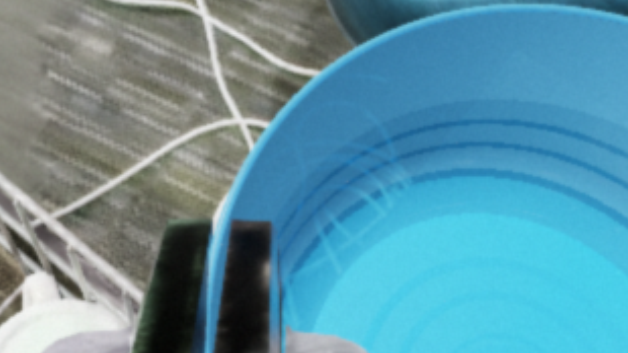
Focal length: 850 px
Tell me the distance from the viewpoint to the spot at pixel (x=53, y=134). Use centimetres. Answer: 119.9 centimetres
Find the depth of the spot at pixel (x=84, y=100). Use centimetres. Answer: 122.7 centimetres
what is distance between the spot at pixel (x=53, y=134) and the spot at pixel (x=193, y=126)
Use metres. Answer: 0.198 metres
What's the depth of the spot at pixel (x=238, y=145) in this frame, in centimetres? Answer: 123.0 centimetres
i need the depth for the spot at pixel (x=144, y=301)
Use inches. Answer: 4.3 inches
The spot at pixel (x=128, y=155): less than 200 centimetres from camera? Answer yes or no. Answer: Yes
